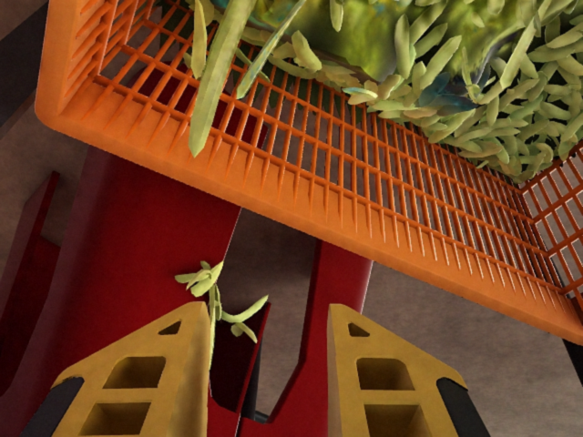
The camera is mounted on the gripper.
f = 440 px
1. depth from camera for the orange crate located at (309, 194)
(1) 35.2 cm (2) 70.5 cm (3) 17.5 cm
1
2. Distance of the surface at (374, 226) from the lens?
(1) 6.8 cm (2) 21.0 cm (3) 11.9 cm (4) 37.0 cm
4
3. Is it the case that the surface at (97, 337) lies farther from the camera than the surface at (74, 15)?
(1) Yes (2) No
1
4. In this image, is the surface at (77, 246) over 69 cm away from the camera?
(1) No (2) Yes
1
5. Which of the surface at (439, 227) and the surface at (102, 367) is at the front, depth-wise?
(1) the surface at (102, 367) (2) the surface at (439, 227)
1
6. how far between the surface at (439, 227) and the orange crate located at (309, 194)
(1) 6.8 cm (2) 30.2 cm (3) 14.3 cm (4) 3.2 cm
3
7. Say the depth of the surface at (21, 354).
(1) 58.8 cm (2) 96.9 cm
1
